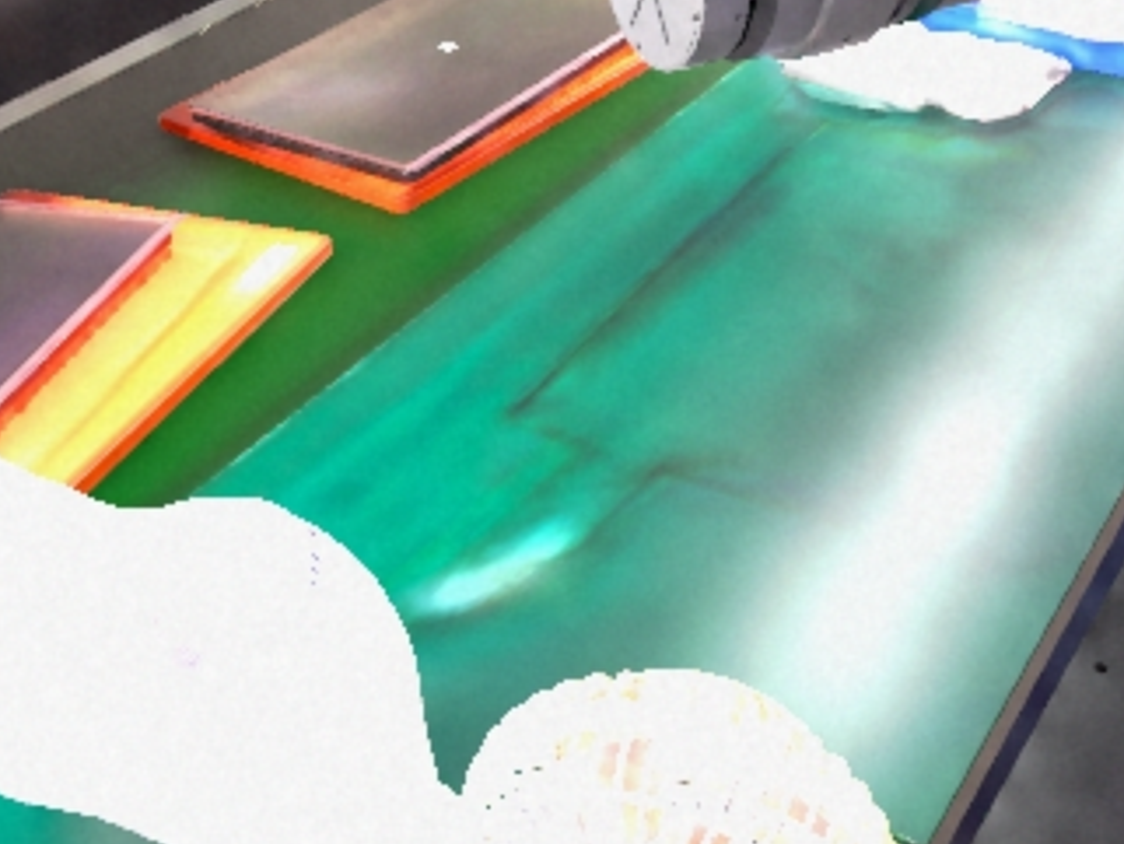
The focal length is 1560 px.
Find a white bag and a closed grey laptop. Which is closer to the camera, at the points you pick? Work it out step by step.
White bag: pixel (292, 719), depth ≈ 46.4 cm
Closed grey laptop: pixel (495, 22), depth ≈ 124.9 cm
Compare the depths: 46.4 < 124.9
Closer to the camera: white bag
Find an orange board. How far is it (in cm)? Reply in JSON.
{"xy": [124, 348], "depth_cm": 92.1}
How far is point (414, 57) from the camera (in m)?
1.20
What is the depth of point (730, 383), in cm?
85.3
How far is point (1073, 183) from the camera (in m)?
1.01
